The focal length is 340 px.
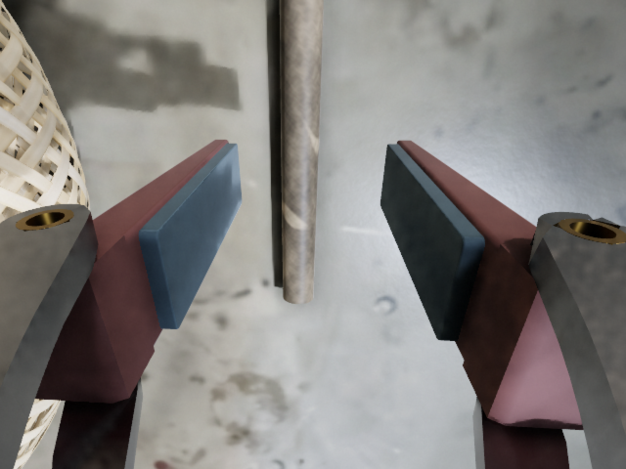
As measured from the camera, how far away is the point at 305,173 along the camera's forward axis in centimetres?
20.0

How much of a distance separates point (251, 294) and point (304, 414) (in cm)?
11.4

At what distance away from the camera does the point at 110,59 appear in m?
0.19

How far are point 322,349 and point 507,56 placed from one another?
22.6 centimetres

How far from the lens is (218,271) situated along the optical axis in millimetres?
237

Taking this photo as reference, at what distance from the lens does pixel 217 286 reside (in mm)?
240

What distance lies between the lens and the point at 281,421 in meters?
0.28

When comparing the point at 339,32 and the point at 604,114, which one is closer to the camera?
the point at 339,32

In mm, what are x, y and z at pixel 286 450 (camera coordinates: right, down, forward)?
(-23, 181, 288)

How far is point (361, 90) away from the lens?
21.1cm

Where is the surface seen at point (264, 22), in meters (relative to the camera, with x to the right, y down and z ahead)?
(-0.028, -0.121, 0.196)

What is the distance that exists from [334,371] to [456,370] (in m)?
0.10

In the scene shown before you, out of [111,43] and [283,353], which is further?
[283,353]

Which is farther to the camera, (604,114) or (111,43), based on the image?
(604,114)

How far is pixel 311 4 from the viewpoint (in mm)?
175

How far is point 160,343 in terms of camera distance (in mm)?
249

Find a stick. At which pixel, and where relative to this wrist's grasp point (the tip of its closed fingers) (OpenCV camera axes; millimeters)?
(303, 202), offset (-5, 0, 98)

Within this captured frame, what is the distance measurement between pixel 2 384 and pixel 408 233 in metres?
0.07
